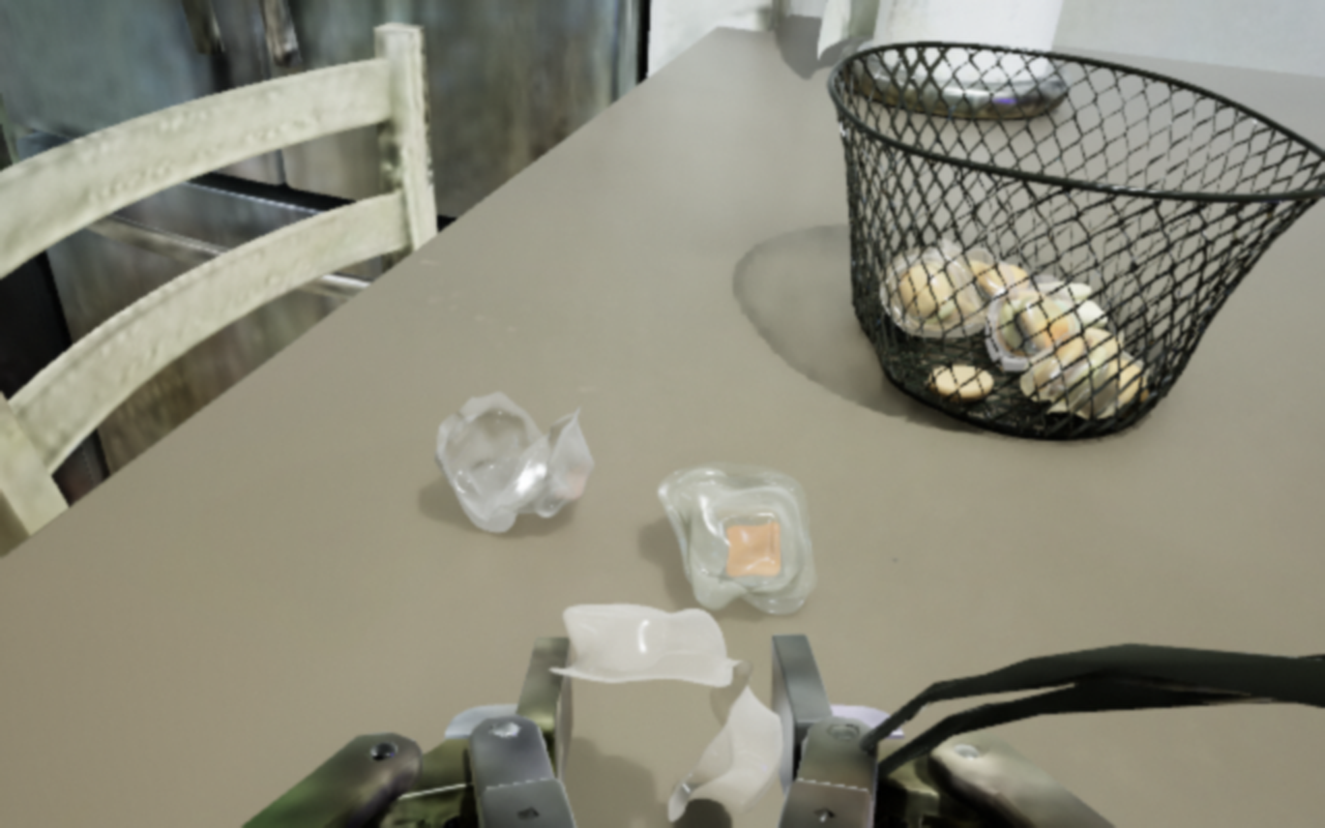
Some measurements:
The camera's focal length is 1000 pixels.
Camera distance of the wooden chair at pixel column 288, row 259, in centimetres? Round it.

72

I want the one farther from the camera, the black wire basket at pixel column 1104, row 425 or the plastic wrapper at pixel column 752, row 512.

black wire basket

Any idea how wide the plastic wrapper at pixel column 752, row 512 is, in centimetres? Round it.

4

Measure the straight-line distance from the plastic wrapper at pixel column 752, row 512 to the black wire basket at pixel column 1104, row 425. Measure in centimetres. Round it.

17

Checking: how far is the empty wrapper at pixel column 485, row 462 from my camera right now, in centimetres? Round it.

34

